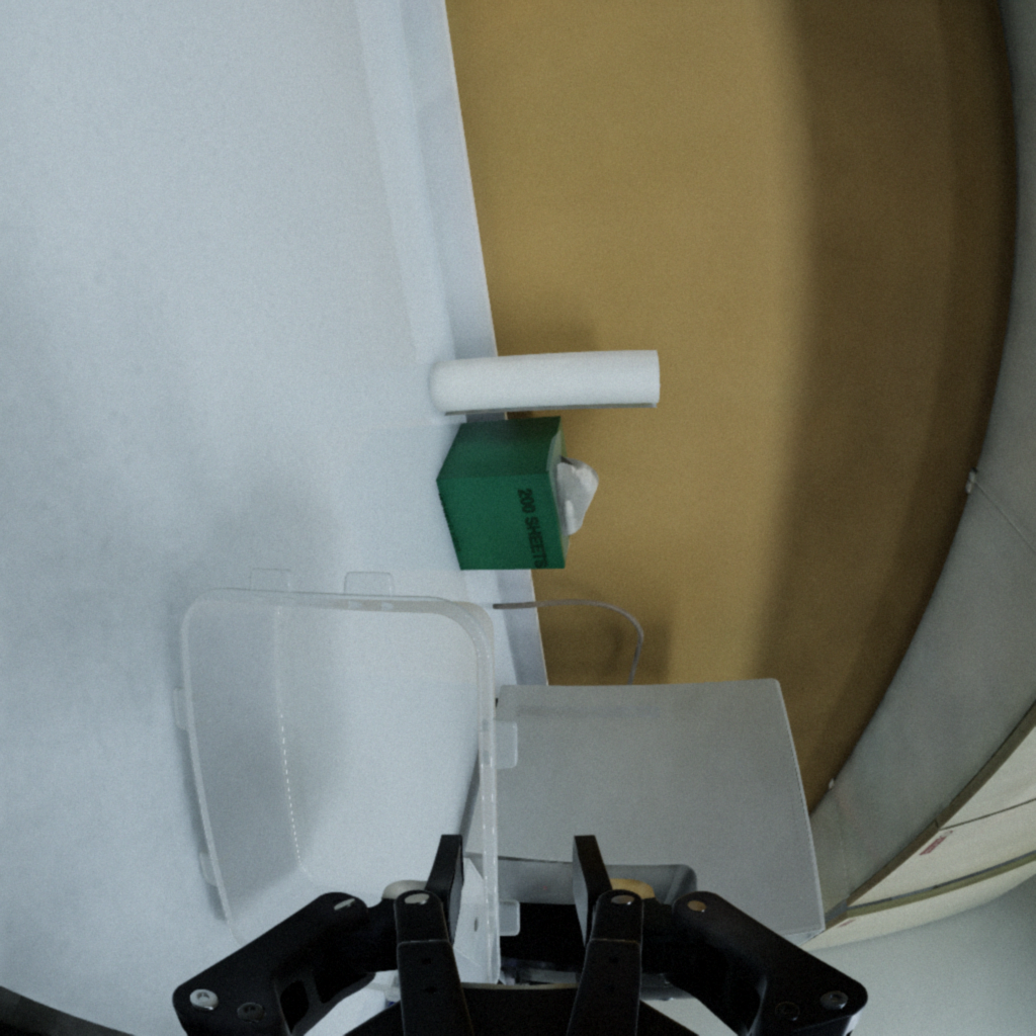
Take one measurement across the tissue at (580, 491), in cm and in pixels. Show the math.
Real size ≈ 7.1 cm
Endpoints: (580, 460), (580, 527)
Size in pixels = 527 - 460 = 67 px
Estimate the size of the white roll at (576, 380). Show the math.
Real size ≈ 21.2 cm
Endpoints: (430, 387), (659, 377)
Size in pixels = √((659 - 430)² + (387 - 377)²) = 229 px
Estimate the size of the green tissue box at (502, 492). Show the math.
Real size ≈ 16.1 cm
Endpoints: (500, 419), (505, 569)
Size in pixels = √((505 - 500)² + (569 - 419)²) = 150 px
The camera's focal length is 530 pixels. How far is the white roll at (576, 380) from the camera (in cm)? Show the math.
Distance from the camera = focal length · real size / size in pixels = 530 · 21.2 / 229 = 49.1 cm
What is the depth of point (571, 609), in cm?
76.4
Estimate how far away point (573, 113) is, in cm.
41.1
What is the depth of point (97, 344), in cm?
13.7
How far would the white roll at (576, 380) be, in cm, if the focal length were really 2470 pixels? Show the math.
Distance from the camera = focal length · real size / size in pixels = 2470 · 21.2 / 229 = 228.7 cm
